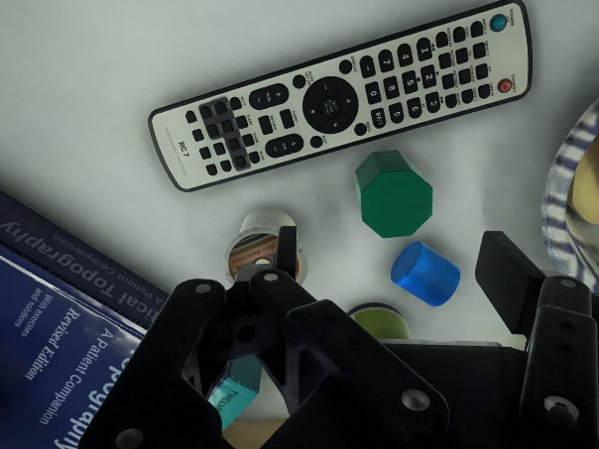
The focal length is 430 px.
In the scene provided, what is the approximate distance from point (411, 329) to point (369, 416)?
0.810 feet

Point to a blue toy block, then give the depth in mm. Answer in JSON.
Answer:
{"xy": [438, 284], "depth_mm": 262}

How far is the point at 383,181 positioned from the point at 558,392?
0.512 feet

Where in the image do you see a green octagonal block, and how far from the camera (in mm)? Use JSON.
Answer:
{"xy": [395, 178], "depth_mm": 223}

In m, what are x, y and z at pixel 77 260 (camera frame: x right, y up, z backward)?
(-0.140, -0.023, -0.271)

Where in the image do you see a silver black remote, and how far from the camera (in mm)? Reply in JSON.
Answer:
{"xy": [409, 68], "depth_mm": 221}

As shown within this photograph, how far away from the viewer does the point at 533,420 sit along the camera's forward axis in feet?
0.24

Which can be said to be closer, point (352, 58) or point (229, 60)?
point (352, 58)

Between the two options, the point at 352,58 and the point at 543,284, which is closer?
the point at 543,284

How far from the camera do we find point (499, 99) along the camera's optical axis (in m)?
0.23

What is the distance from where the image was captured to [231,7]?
23.2 centimetres

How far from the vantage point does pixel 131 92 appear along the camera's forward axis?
0.825ft

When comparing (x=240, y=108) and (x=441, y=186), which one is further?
(x=441, y=186)

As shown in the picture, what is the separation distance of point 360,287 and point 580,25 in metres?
0.20

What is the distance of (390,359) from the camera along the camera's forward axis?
8.4 cm

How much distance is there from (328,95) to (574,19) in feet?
0.46

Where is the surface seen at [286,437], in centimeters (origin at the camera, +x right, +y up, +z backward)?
(-0.2, -3.8, -7.6)

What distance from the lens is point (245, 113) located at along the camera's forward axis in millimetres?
232

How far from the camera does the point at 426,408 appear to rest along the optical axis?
7.3cm

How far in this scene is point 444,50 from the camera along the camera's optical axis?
0.22m
